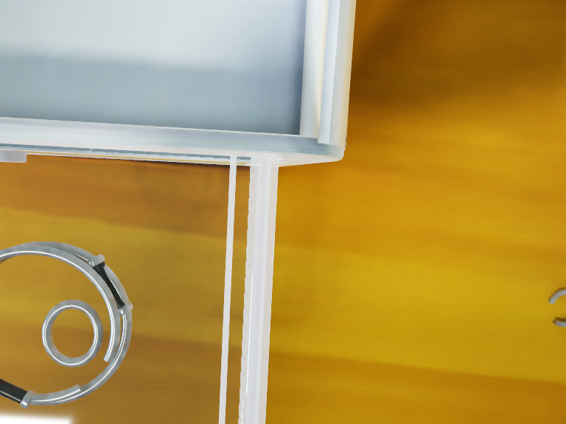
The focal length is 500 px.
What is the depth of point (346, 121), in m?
0.09
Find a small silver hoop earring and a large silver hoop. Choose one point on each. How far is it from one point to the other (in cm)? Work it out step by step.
Small silver hoop earring: pixel (96, 323), depth ~ 15.2 cm
Large silver hoop: pixel (104, 375), depth ~ 15.3 cm
Gap across the image ~ 1.6 cm
Depth gap = 15.3 - 15.2 = 0.1 cm
Straight-line distance = sqrt(gap across the image**2 + depth gap**2) = sqrt(1.6**2 + 0.1**2) = 1.6 cm
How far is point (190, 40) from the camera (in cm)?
9.3
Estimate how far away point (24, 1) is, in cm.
8.9
